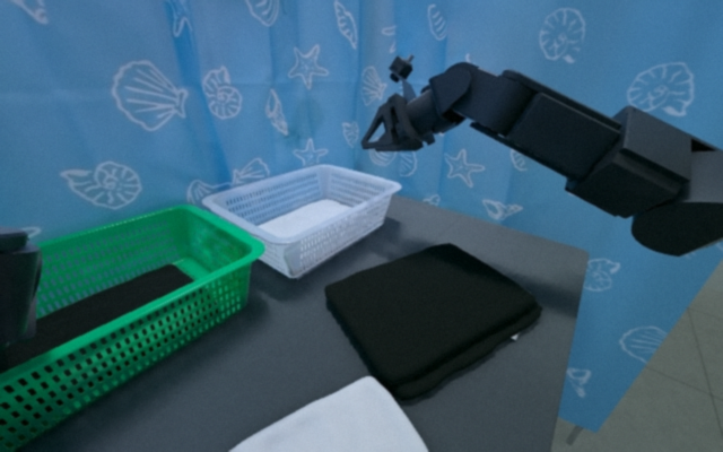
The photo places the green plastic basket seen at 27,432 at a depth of 26.9 centimeters.
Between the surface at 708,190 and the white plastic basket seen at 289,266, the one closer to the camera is the surface at 708,190.
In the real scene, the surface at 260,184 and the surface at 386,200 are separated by 28.1 centimeters, point to point.
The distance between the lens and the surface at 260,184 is 62.9 centimeters.
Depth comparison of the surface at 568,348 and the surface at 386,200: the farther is the surface at 386,200.
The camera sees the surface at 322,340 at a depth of 39.0 centimeters.
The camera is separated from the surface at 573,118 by 33.6 centimeters.
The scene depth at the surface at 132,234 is 47.8 centimeters.
